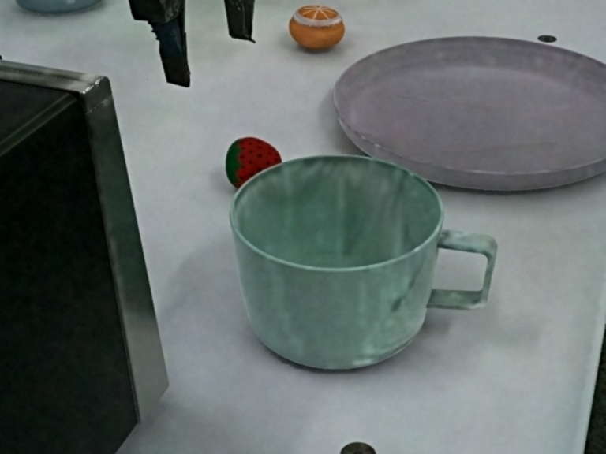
Tell me the distance from the viewpoint to the plate at (469, 88). No need to be exact. Write numbers in words. eighty-three centimetres
Please report the distance between the lens and the green cup at (338, 262). No need to be exact. Write numbers in words. sixty-one centimetres
Which of the spot at pixel (260, 78) or the spot at pixel (336, 177) is the shorter distance from the camera? the spot at pixel (336, 177)
depth of the spot at pixel (79, 169)
No need to be exact. Write numbers in words. thirty-eight centimetres
What's the straight distance from the spot at pixel (79, 399) over to the green cup at (338, 262)? No need to be exact. Write numbers in words. twenty-four centimetres
When you look at this photo, can you tell me which of the two, the spot at pixel (250, 194) or the spot at pixel (79, 399), is positioned farther away from the camera that took it? the spot at pixel (250, 194)
i need the depth for the spot at pixel (235, 404)
No need to be exact. Write numbers in words. fifty-one centimetres
What's the 3D distance the plate at (469, 88) to the spot at pixel (250, 194)? No need to be exact. Write numbers in words. thirty-five centimetres
